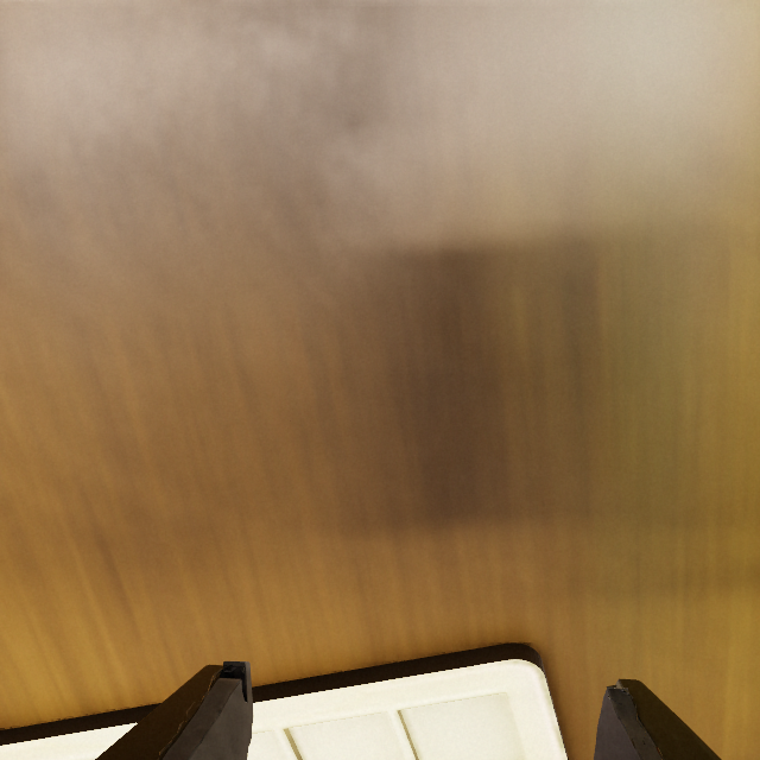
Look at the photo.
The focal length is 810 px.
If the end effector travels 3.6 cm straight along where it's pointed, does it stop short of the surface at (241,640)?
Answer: Yes.
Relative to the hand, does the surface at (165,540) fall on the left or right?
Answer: left
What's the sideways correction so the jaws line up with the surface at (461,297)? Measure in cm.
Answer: Approximately 0.5 cm right.
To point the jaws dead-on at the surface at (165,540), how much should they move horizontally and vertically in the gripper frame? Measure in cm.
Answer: It's 5.9 cm left and 3.3 cm down.
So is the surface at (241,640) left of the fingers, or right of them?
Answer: Hmm, left.
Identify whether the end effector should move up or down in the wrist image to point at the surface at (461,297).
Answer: Up.
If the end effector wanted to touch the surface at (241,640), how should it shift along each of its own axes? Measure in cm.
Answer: Go 4.4 cm left, 6.1 cm down and 7.8 cm forward.
